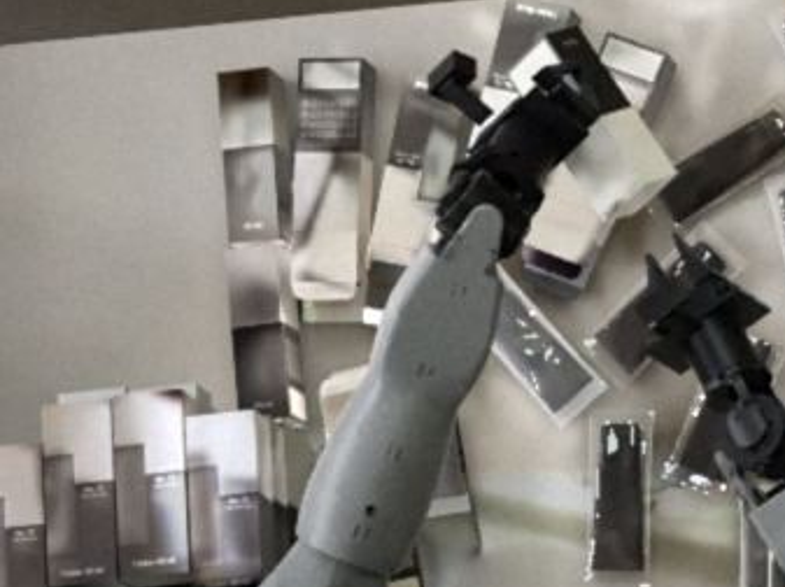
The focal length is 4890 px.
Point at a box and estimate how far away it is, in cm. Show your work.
Pixel: (222, 553)
Edges: (188, 512), (272, 508)
Apparent size = sqrt((272 - 188)^2 + (512 - 508)^2) = 84 px
Real size ≈ 7.3 cm
Depth = focal length * real size / apparent size = 4890 * 7.3 / 84 = 425.0 cm
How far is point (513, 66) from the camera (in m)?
4.392
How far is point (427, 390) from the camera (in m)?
4.195
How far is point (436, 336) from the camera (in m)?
4.186
